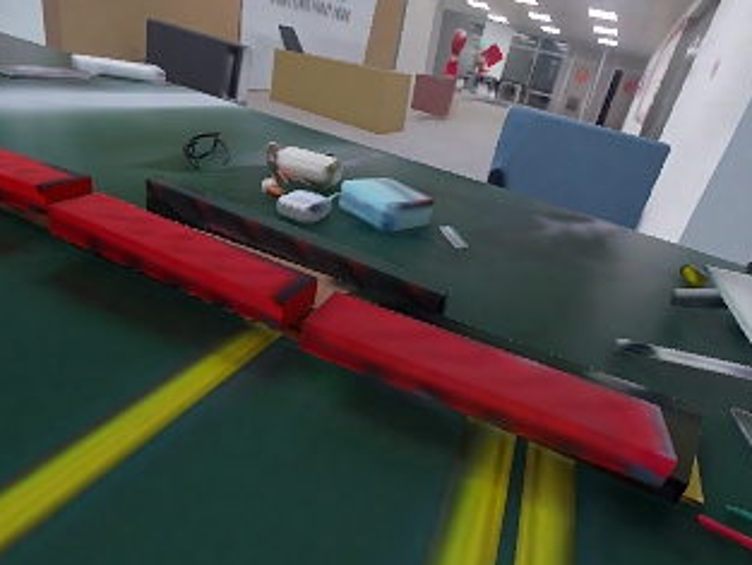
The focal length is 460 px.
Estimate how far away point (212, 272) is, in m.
0.294
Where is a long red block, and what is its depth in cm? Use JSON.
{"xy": [609, 441], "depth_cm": 24.0}
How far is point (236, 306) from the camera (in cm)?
29.5
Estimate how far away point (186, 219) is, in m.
0.429
